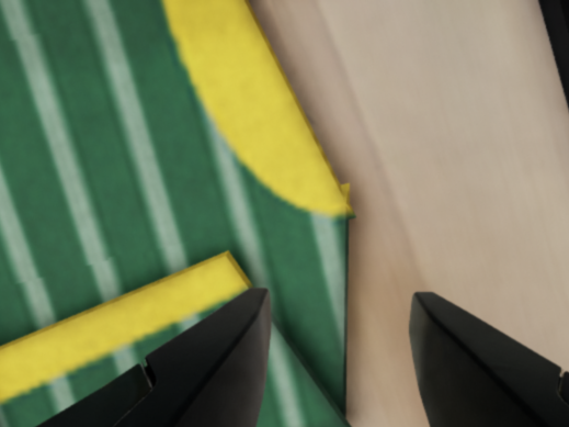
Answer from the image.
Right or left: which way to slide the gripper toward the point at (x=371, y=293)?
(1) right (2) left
1

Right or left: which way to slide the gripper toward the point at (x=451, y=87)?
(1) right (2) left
1

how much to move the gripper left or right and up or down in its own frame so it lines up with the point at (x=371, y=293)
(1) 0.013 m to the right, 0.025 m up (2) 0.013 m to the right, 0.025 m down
2

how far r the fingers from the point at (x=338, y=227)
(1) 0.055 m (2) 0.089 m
1

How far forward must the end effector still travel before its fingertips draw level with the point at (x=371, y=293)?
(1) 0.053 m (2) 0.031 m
1

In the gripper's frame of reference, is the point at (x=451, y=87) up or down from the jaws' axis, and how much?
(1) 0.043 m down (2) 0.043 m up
2

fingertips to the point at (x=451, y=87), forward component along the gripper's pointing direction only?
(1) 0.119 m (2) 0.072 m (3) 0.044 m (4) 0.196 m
2

